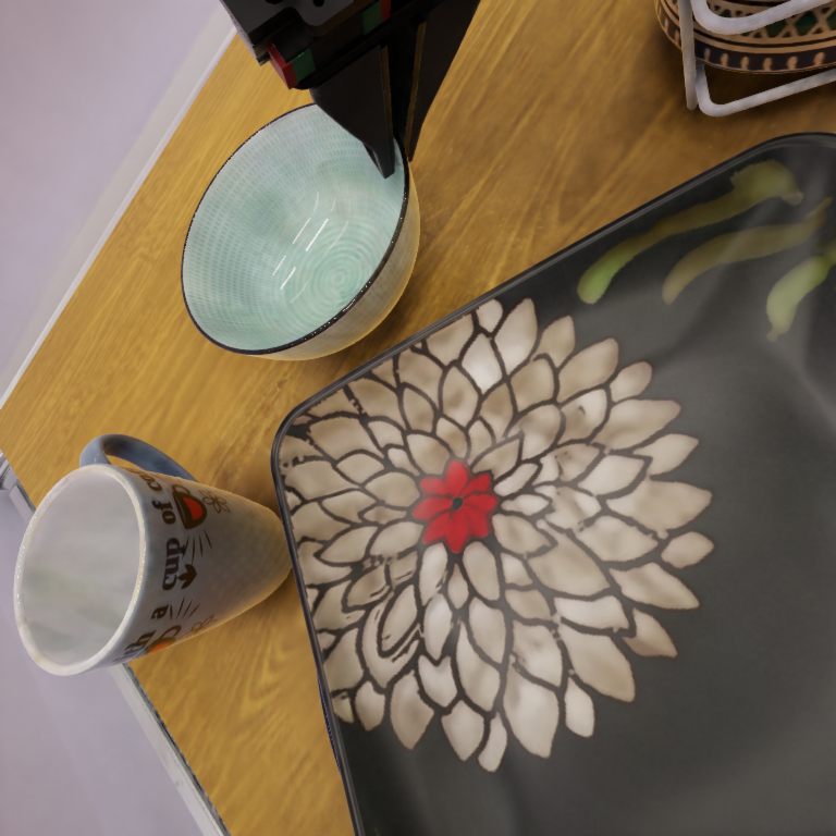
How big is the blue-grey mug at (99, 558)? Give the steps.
Physical size ≈ 8.0 cm
Opposite edges: (30, 521), (220, 624)
Size in the image = sqrt((220 - 30)^2 + (624 - 521)^2) = 216 px
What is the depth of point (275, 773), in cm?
21.2
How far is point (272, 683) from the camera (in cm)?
22.3
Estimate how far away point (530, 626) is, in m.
0.14
